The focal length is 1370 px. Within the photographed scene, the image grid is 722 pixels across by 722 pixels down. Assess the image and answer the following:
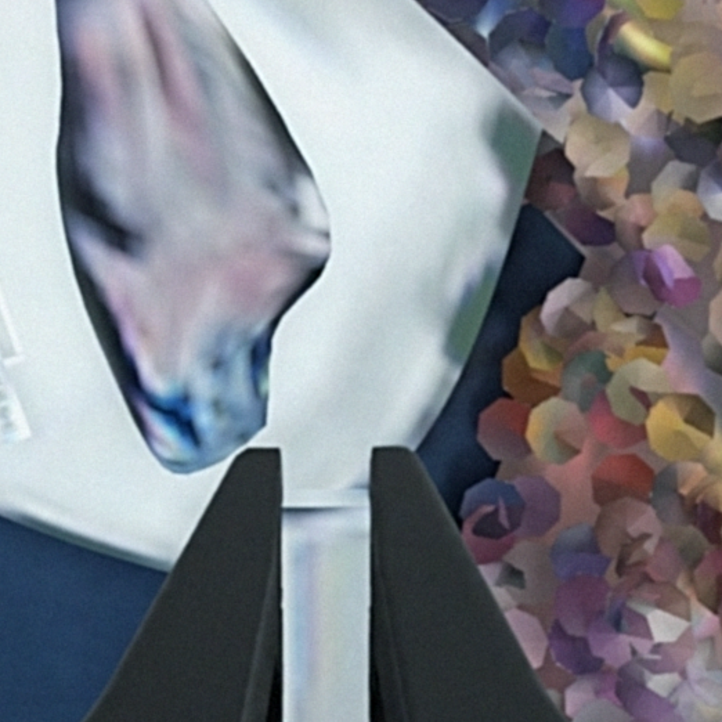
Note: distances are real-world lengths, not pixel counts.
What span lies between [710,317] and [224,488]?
96 mm

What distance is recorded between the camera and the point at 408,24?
0.545 ft

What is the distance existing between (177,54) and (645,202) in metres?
0.063

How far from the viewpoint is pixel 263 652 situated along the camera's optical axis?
0.080 meters

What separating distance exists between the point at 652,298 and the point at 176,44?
2.68 inches

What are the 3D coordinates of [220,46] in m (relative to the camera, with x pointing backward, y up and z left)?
(-0.159, 0.036, 0.016)

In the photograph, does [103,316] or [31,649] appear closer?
[103,316]

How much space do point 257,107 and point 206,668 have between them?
0.324ft

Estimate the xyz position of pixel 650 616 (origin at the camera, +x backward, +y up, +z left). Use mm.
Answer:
(-176, -33, -37)

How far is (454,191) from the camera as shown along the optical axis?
168mm

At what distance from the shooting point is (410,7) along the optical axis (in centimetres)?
16.7

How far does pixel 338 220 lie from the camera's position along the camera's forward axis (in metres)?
0.165

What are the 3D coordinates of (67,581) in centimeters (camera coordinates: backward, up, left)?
(-18.1, -2.9, 3.9)

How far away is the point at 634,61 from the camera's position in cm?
17.1

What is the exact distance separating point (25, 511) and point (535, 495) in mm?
67

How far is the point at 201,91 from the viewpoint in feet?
0.510

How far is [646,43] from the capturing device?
0.171 meters

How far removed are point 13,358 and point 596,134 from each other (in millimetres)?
78

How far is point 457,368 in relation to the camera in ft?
0.571
